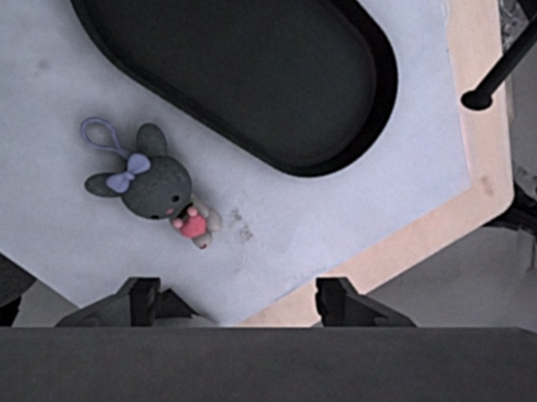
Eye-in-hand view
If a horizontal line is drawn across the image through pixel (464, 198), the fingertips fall below it.
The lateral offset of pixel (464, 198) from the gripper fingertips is 13 inches right.
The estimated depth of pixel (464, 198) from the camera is 16 inches.
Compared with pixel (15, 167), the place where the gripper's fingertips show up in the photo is lower.
